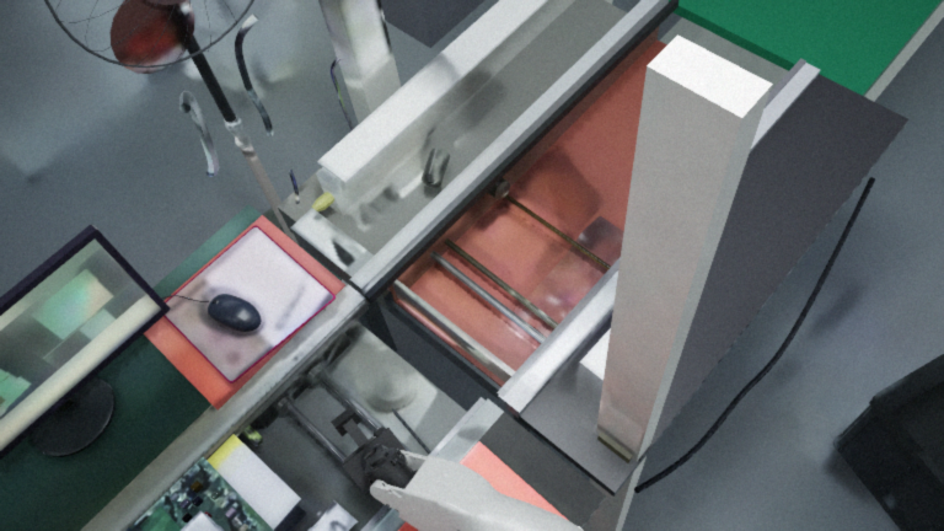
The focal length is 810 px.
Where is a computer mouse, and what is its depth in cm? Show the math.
Pixel: (231, 310)
Edges: (211, 301), (259, 325)
Span in pixels = sqrt((259 - 211)^2 + (325 - 301)^2) = 54 px
Real span ≈ 10.7 cm
Depth = focal length * real span / span in pixels = 810 * 10.7 / 54 = 160.5 cm
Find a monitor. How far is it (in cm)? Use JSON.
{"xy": [69, 406], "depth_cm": 152.5}
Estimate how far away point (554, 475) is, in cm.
141.4
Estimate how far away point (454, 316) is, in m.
1.772
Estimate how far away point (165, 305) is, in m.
1.528
